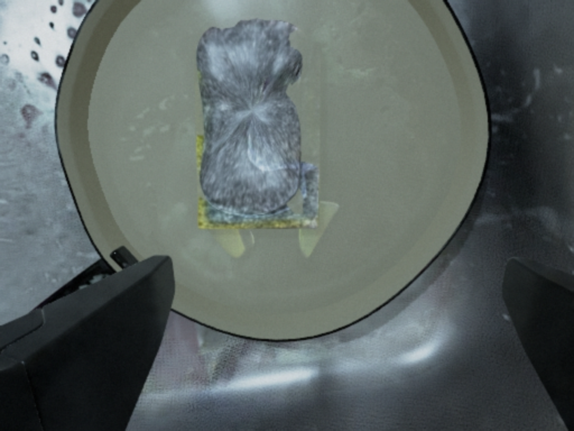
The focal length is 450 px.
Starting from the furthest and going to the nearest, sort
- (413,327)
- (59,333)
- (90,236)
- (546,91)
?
(413,327) > (90,236) > (546,91) > (59,333)

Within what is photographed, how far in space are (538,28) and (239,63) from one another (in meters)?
0.144

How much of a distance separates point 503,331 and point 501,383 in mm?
31

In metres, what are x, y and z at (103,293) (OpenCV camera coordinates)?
(-0.034, 0.014, 0.083)

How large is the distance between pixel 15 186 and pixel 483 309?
307mm

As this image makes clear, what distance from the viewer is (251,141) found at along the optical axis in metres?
0.254

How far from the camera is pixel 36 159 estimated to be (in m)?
0.285

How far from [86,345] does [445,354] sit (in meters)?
0.263

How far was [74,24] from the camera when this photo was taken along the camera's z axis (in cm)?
26.6

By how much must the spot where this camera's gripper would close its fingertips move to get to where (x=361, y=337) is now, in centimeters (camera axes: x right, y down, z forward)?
(3.8, 6.6, 19.1)

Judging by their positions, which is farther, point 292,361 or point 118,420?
point 292,361

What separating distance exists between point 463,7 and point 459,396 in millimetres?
222

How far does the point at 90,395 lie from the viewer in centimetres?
7.5

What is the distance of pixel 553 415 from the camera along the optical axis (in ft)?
0.686

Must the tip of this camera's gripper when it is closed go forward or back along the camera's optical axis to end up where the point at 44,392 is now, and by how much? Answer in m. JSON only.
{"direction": "back", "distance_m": 0.047}

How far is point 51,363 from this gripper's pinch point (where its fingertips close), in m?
0.065

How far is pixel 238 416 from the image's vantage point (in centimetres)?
28.9

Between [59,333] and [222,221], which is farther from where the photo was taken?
[222,221]

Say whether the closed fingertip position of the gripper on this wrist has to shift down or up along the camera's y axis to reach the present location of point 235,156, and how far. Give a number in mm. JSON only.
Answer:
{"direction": "up", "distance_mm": 49}

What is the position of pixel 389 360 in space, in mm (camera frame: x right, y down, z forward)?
(68, 96, 298)

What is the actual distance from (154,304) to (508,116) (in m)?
0.208

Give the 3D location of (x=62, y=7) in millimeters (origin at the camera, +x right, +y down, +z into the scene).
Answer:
(-132, -122, 263)

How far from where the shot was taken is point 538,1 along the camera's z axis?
0.190m

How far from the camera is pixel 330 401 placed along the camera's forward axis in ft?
0.944

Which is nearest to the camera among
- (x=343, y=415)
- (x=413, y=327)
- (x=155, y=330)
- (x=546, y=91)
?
(x=155, y=330)

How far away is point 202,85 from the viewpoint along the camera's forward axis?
0.249 m
